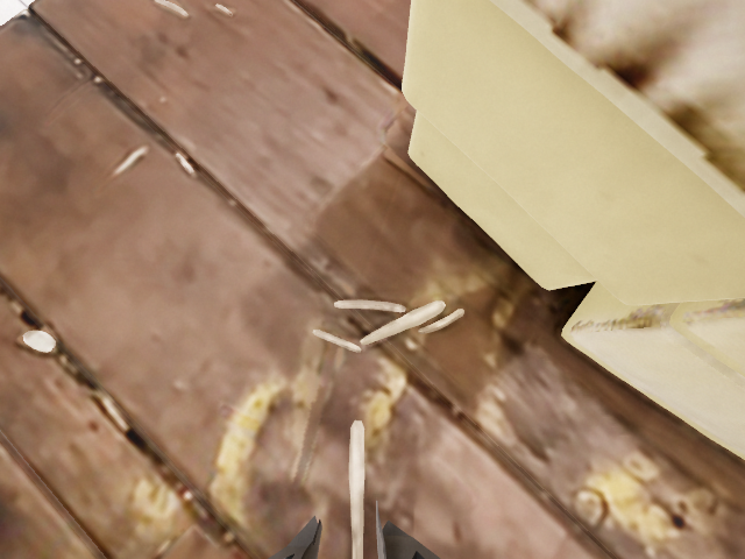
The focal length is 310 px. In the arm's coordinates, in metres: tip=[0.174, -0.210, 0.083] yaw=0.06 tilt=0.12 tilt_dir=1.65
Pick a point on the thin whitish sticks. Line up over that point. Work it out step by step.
Thin whitish sticks: at (357, 510)
Going straight down, the gripper lands at: (354, 479)
Offset right in the picture ~ 0.001 m
Offset up in the picture ~ -0.011 m
Picture right, in the arm's axes = (cos(yaw), sin(yaw)) = (cos(0.06), sin(0.06)) = (0.998, 0.060)
Picture up, in the arm's axes = (-sin(yaw), cos(yaw)) = (-0.060, 0.998)
Move = offset right * picture right + offset up * picture up = 0.001 * (0.998, 0.060) + (-0.011) * (-0.060, 0.998) = (0.002, -0.011) m
Target = tip + move = (0.174, -0.210) + (0.002, -0.011) = (0.176, -0.221) m
Distance to move = sqrt(0.002**2 + (-0.011)**2) = 0.011 m
Lined up before the move (within 0.02 m)? 0.011 < 0.02, so yes
